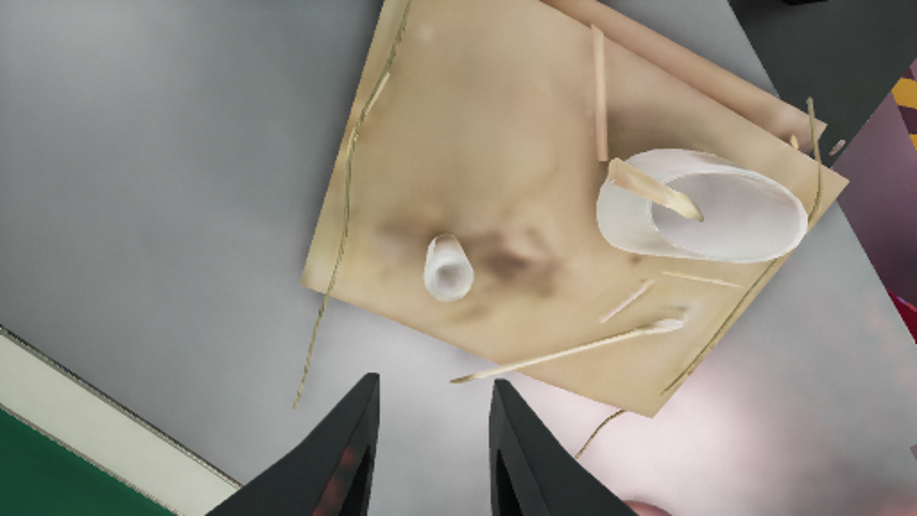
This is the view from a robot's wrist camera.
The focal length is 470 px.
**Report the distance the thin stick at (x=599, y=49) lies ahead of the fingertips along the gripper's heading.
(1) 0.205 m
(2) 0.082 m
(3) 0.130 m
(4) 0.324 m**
(2)

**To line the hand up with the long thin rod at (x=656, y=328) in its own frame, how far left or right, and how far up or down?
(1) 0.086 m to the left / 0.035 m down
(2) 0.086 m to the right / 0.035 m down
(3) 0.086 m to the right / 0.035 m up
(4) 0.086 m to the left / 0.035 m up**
(2)

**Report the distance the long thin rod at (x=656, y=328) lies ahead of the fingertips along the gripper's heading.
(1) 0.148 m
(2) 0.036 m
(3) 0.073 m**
(3)

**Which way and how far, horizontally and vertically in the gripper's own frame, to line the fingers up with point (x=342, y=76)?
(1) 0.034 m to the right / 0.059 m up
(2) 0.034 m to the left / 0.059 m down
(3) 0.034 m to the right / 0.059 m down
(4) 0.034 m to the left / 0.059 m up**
(4)

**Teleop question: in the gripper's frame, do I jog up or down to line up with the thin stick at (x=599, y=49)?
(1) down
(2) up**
(2)

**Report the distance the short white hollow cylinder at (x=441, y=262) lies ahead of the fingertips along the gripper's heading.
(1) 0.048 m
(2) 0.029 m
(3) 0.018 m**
(1)

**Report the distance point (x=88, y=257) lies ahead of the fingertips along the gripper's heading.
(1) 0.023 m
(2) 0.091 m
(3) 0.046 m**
(2)

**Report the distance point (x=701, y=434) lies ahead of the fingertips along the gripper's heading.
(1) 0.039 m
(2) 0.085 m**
(2)

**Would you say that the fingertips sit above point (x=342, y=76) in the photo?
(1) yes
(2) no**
(2)

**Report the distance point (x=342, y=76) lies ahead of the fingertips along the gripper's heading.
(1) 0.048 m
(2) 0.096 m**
(2)

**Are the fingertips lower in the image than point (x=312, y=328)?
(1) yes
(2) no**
(1)

